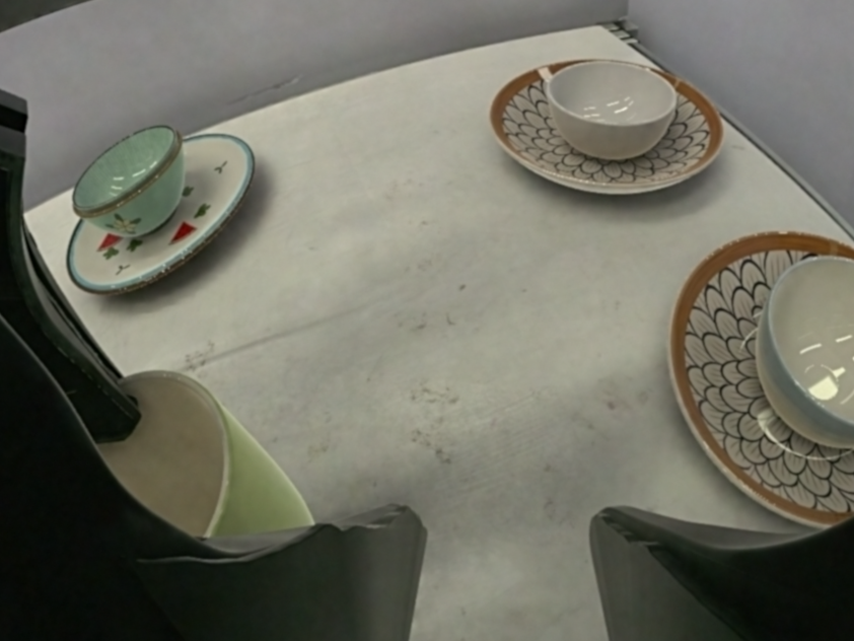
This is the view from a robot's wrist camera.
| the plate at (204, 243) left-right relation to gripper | left |
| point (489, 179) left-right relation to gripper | left |
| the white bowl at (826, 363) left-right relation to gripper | right |
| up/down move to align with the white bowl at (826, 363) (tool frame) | down 6.7 cm |
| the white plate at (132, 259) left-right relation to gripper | left |
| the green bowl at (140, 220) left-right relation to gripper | left |
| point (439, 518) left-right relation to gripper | left |
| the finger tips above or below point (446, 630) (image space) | above |
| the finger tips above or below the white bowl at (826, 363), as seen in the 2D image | below |
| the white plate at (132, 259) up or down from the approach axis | down |
